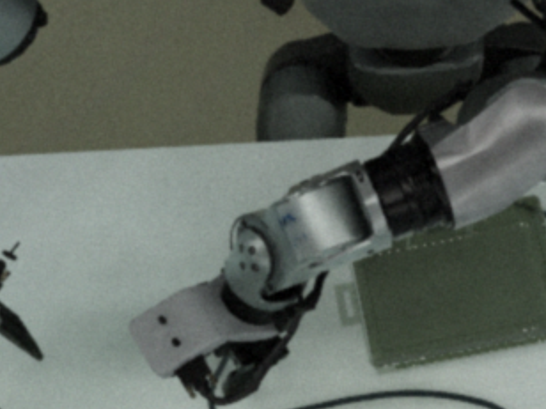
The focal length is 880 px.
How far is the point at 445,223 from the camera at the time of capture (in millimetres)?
558

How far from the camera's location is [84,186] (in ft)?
2.780

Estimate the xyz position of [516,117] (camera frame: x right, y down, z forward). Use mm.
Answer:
(146, -51, 535)

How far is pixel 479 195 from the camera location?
0.542 meters

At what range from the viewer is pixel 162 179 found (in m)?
0.839

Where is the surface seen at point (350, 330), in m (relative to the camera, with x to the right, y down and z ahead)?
(0.067, 0.109, 0.754)

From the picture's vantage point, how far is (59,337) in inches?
31.05

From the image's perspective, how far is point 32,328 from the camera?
79.6 cm

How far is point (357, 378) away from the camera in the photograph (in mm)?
736

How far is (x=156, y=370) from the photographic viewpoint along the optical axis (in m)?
0.613

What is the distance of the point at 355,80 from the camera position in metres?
0.885

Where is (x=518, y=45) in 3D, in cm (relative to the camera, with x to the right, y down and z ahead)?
(24.6, -15.7, 90.2)

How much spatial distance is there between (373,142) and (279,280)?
278 mm
